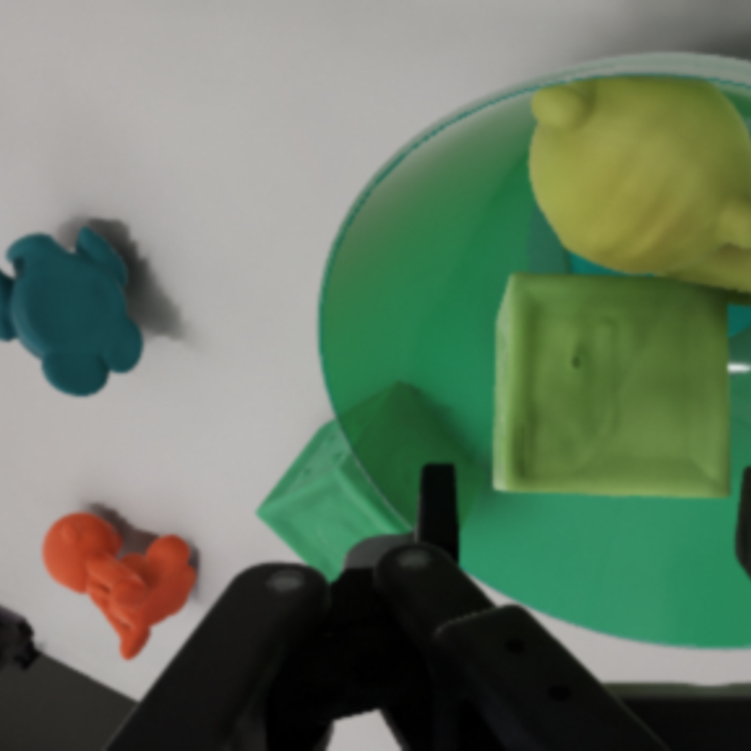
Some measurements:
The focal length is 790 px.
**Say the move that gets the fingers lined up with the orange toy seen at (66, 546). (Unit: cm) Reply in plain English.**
The move is 23.3 centimetres to the left and 13.8 centimetres down.

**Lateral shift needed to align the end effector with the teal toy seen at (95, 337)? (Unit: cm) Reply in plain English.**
It comes to 16.4 centimetres to the left.

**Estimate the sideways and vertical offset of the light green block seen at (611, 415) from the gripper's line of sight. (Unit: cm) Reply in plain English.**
0.9 centimetres to the right and 0.9 centimetres up should do it.

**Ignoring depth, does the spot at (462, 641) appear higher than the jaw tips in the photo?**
No.

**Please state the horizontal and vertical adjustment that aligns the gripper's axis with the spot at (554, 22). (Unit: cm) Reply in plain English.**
That's 0.2 centimetres to the left and 10.2 centimetres up.

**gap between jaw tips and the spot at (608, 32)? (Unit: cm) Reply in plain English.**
The fingertips are 12.1 centimetres from the spot at (608, 32).

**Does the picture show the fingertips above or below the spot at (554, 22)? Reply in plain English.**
The fingertips appear below the spot at (554, 22) in the picture.

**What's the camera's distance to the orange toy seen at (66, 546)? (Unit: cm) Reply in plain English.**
It's roughly 42.1 centimetres from the lens.

